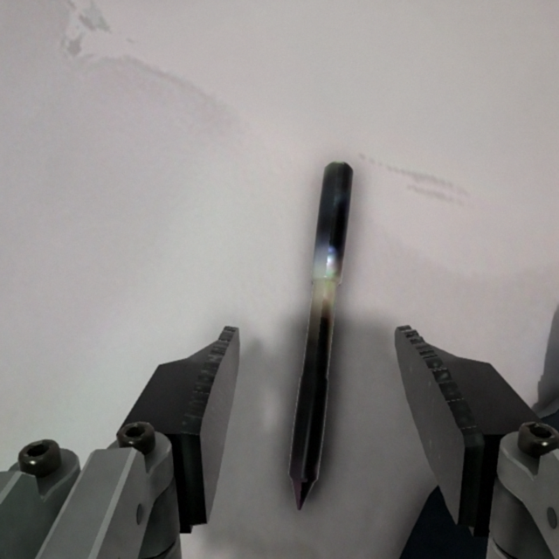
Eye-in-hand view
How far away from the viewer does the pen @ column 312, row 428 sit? ~0.174 metres
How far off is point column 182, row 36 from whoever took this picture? ~0.261 metres
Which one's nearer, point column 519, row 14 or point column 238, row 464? point column 238, row 464
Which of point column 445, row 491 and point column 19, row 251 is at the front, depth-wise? point column 445, row 491
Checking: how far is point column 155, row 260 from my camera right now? ~0.219 metres
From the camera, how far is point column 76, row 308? ~0.218 metres
